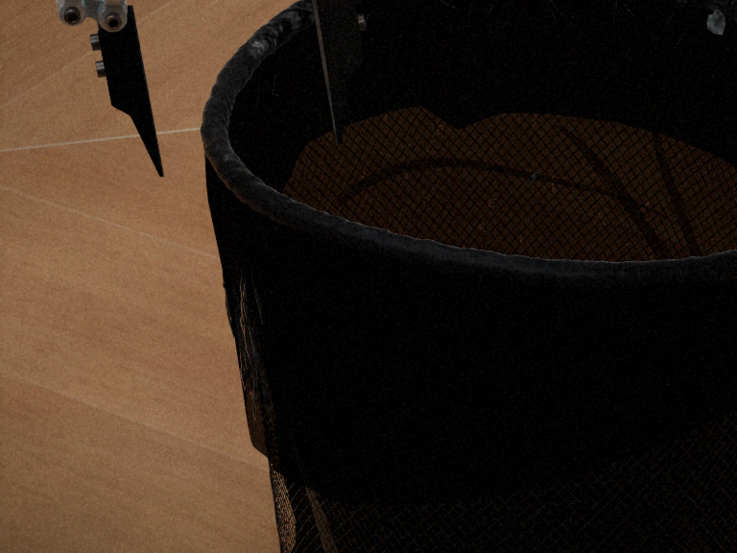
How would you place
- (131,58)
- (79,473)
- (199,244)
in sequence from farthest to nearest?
(199,244), (79,473), (131,58)

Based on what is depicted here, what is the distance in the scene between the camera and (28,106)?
1.398 metres

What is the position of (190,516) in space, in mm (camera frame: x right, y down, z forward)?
(-79, 106, 1064)

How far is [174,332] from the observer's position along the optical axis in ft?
3.909

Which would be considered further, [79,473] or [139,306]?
[139,306]

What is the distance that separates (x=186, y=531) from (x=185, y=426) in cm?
8.0

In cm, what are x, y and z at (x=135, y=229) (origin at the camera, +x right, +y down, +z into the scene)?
(-12.4, -2.5, 127.7)

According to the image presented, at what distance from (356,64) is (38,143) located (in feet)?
1.937

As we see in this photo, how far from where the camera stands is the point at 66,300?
1.217 m

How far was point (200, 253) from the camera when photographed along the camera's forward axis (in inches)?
49.45

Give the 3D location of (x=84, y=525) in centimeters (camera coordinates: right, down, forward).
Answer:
(-12.5, 11.0, 105.8)

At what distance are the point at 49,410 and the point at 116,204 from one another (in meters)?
0.196

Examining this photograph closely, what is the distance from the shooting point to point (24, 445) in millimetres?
1109

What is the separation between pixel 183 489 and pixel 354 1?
358 mm

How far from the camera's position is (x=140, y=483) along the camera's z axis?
3.559 ft

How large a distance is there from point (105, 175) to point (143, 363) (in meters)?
0.191

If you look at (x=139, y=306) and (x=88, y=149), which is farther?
(x=88, y=149)

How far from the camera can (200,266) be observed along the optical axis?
4.086 feet

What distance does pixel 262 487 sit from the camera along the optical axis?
3.551 ft

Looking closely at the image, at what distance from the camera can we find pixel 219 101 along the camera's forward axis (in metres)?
0.841

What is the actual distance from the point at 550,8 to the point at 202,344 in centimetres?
32.2

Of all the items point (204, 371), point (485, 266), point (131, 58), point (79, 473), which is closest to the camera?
point (485, 266)

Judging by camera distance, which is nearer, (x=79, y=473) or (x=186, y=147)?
(x=79, y=473)
